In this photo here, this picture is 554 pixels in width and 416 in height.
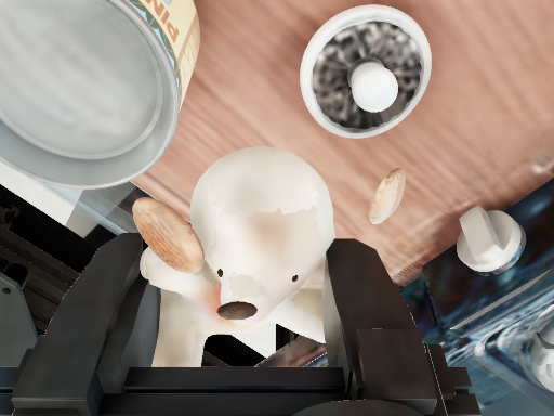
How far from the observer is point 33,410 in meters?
0.097

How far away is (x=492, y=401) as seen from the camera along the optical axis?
263mm

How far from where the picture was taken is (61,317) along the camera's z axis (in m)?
0.111

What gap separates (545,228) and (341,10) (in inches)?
4.86

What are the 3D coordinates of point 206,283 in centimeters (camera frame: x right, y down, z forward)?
(-1.8, 2.0, 13.5)

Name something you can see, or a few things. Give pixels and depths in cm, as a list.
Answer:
- toy dog (262, 224): 11.8 cm

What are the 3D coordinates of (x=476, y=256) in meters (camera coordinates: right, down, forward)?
(0.084, 0.020, 0.219)

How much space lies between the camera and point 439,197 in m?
0.238

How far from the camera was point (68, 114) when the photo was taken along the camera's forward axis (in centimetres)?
16.0

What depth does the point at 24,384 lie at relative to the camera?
98 mm

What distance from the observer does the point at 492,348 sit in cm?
24.0

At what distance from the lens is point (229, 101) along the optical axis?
20.8 centimetres

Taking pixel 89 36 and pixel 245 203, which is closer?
pixel 245 203

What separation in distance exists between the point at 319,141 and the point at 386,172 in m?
0.034

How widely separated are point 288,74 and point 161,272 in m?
0.106

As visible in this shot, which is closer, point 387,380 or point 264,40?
point 387,380

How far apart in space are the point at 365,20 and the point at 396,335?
0.107 metres

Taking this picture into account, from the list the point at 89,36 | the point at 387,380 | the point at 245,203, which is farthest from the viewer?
the point at 89,36
